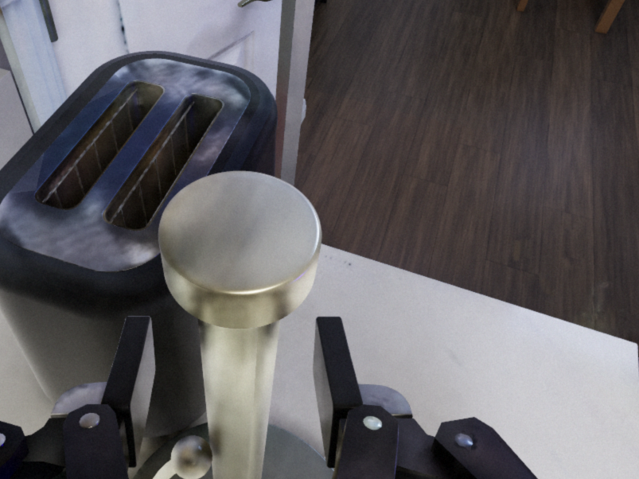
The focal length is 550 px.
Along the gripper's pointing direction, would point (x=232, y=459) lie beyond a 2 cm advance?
No
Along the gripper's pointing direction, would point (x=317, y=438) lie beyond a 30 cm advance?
No
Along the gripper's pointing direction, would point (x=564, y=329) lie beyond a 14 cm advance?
Yes
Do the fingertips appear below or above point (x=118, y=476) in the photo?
In the photo, the fingertips are above point (x=118, y=476).
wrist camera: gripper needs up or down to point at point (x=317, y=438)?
Needs to go down.
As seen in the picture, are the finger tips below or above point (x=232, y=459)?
In the picture, the finger tips are above point (x=232, y=459).
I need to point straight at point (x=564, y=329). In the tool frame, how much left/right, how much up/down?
The gripper should go 29.0 cm right and 18.8 cm down.
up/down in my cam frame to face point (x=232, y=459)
Direction: down.
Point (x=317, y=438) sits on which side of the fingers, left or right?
Hmm, right.
